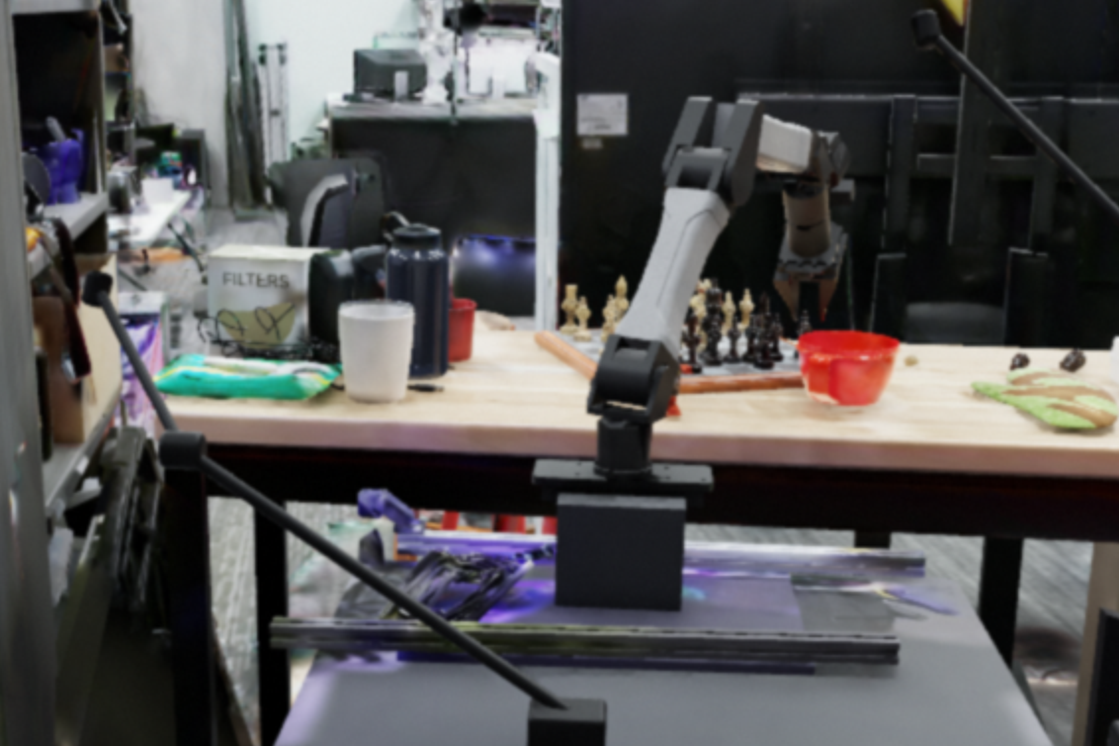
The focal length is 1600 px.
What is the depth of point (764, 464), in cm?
204.5
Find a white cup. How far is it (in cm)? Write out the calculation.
Pixel: (378, 333)
Edge pixels: (340, 352), (410, 352)
Span in the image = 410 − 340 = 70 px
True span ≈ 9.3 cm
Depth = focal length × true span / span in the image = 1600 × 9.3 / 70 = 212.6 cm
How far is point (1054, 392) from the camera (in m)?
2.181
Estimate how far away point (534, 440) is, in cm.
205.8
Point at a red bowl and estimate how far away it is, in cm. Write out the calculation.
Pixel: (868, 361)
Edge pixels: (801, 368), (895, 368)
Span in the image = 895 − 801 = 94 px
True span ≈ 12.7 cm
Depth = focal length × true span / span in the image = 1600 × 12.7 / 94 = 216.2 cm
